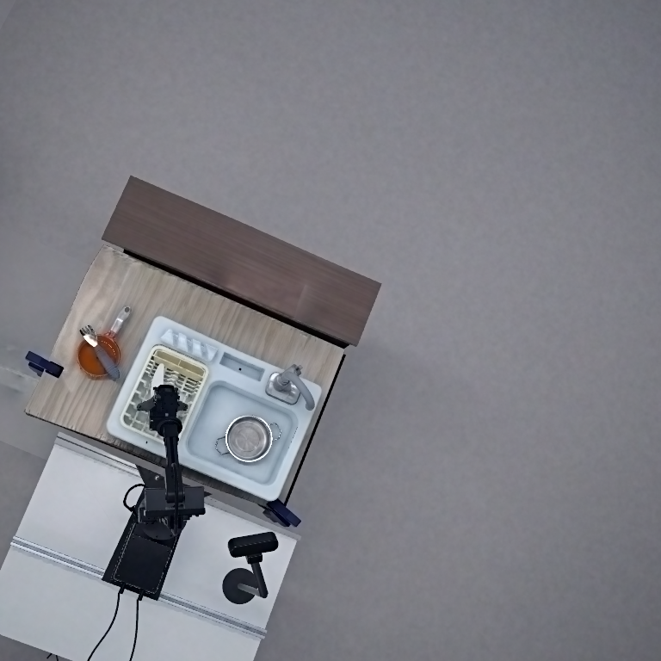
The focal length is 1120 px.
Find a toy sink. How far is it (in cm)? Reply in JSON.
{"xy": [218, 402], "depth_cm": 242.6}
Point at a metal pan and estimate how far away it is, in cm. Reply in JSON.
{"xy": [245, 441], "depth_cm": 242.2}
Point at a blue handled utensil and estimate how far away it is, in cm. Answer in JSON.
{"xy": [100, 355], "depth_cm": 238.3}
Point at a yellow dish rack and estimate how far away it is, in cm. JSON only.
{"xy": [176, 365], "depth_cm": 235.8}
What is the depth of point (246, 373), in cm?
243.1
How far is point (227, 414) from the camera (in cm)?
242.6
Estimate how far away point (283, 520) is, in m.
2.488
